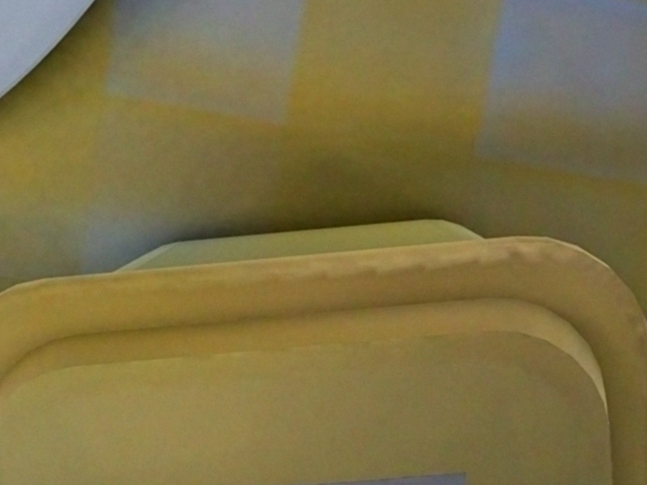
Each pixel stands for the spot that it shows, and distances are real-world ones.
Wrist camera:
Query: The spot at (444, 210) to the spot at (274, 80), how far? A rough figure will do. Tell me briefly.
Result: It's about 3 centimeters.
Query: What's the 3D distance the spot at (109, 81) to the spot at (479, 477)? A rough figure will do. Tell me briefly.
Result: Roughly 9 centimeters in a straight line.
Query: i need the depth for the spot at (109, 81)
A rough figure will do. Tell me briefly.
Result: It's 18 centimeters away.
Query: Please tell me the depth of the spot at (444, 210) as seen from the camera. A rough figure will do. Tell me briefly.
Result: I'd estimate 18 centimeters.
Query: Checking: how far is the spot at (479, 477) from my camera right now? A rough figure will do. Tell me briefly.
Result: Estimated at 11 centimeters.
